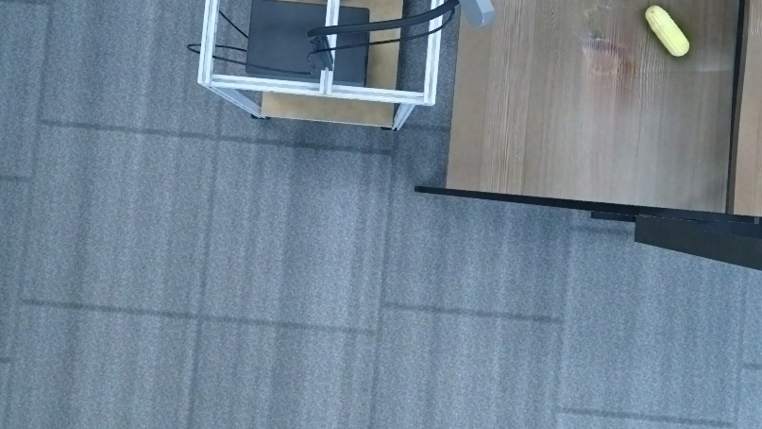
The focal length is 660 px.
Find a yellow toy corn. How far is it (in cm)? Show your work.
Location: (678, 42)
Edges: (649, 7), (684, 54)
Span in pixels = sqrt((684 - 649)^2 + (54 - 7)^2) = 59 px
True span ≈ 9.7 cm
Distance = focal length * true span / span in pixels = 660 * 9.7 / 59 = 108.5 cm
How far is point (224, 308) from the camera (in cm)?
182.6
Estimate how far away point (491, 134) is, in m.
1.127
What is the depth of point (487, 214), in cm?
183.9
